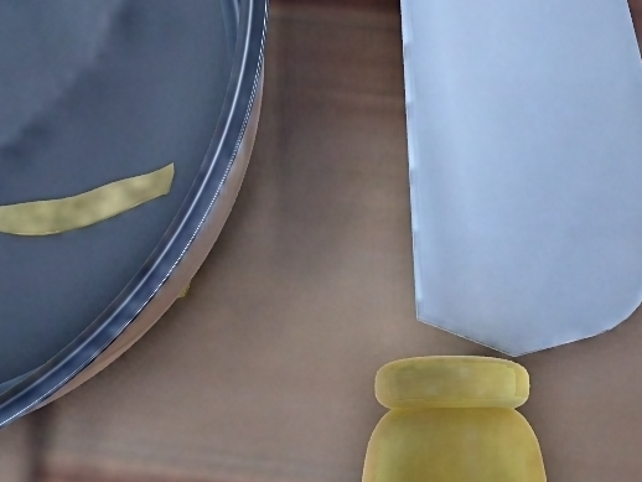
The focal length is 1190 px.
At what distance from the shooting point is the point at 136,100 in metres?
0.15

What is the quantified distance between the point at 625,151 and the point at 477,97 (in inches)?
0.64

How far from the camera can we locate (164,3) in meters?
0.15

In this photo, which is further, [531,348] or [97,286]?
[97,286]

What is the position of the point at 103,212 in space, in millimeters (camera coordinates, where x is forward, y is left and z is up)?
(145, 26, 3)

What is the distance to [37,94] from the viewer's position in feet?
0.49

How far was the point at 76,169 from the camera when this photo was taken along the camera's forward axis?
0.481ft

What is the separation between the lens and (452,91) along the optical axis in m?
0.12

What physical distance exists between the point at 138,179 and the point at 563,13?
54 millimetres

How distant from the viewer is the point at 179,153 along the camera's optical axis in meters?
0.14

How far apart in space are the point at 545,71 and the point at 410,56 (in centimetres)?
1.4

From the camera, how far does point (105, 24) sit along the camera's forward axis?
0.15 meters

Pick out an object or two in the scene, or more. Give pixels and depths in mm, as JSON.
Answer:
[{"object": "knife", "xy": [559, 53], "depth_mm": 124}, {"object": "yellow cloth", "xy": [22, 223], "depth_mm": 145}]

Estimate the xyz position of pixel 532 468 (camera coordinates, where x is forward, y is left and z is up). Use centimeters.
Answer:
(11.1, -2.0, -2.2)

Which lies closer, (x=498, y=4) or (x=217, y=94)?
(x=498, y=4)

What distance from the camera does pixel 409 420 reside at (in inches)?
4.43
